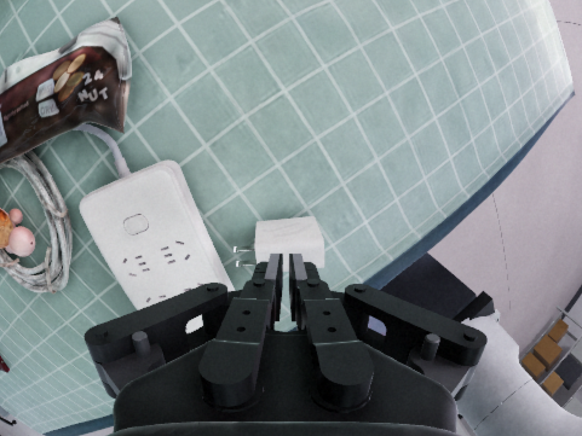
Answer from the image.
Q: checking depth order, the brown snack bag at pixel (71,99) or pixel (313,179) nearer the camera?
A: The brown snack bag at pixel (71,99) is the nearer one.
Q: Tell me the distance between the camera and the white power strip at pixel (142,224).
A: That's 19.2 cm.
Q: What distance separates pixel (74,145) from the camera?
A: Close to 18.4 cm.
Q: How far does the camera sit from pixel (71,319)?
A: 24.6 cm.
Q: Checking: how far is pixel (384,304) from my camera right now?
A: Looks like 9.4 cm.
